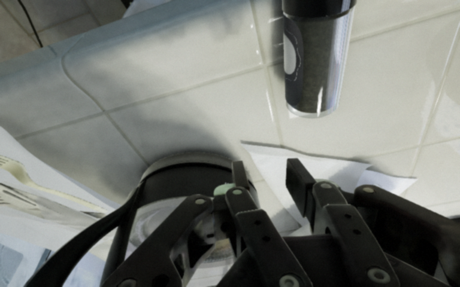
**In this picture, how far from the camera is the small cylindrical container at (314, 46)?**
15.9 cm

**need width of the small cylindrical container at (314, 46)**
4.2 cm

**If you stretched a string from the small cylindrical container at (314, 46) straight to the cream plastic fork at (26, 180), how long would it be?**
32.0 cm

